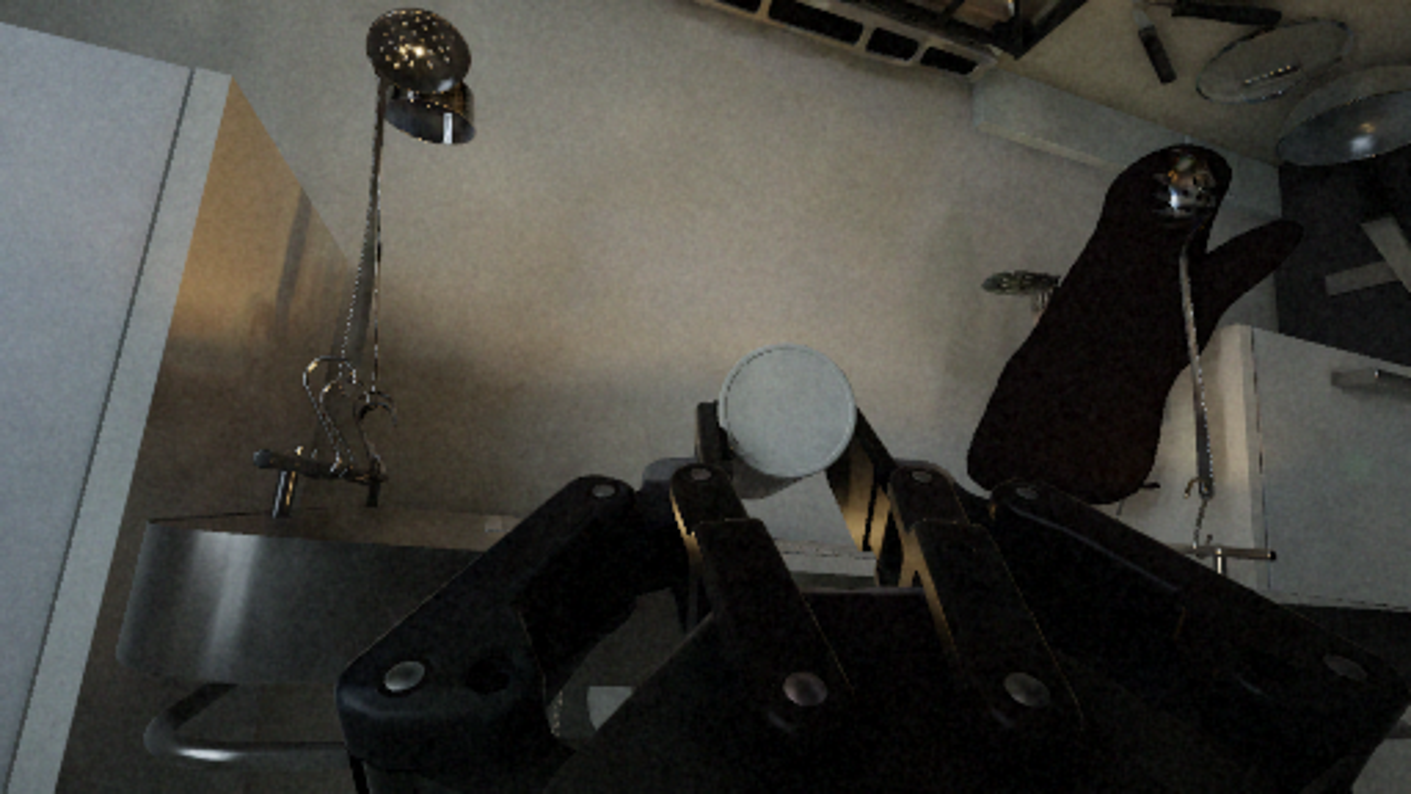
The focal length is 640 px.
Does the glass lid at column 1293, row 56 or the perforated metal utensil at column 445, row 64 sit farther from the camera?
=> The glass lid
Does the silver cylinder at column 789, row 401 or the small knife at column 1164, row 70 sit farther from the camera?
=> The small knife
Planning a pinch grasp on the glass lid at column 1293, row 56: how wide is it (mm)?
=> 105 mm
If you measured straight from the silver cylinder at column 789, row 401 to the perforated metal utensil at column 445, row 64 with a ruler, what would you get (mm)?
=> 519 mm
